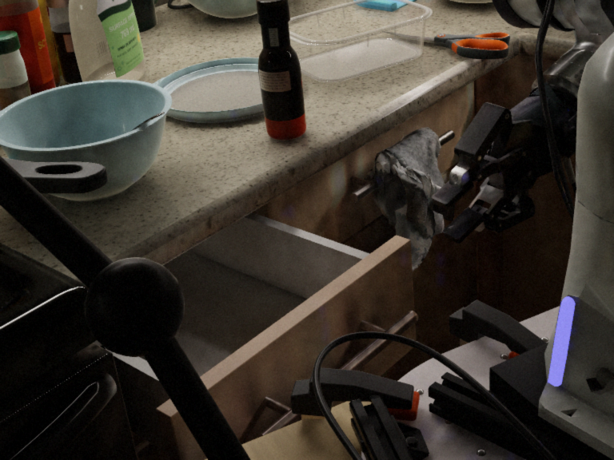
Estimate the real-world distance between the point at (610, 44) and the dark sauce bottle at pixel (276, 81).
19.5 inches.

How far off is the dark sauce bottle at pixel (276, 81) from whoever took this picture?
39.3 inches.

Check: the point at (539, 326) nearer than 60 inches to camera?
Yes.

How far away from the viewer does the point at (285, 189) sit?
38.9 inches.

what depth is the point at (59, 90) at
39.9 inches.

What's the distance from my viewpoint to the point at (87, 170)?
25.7 inches.

